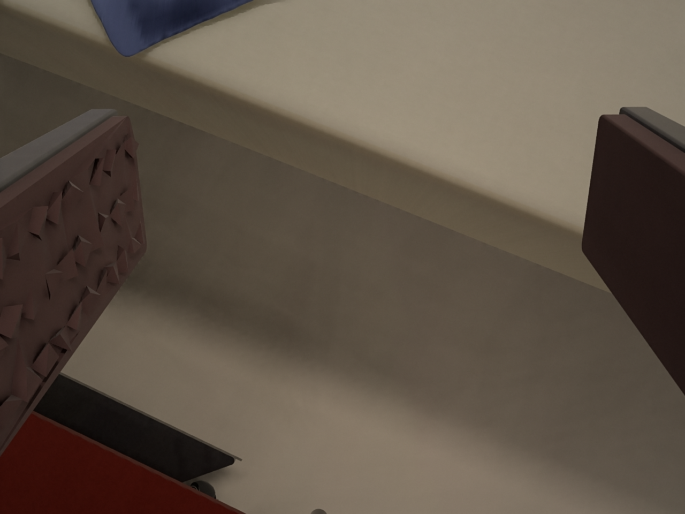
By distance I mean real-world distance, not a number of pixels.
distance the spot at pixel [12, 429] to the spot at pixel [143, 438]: 29.7 inches.
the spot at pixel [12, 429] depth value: 2.5 inches.
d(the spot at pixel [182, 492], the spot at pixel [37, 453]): 5.4 inches.
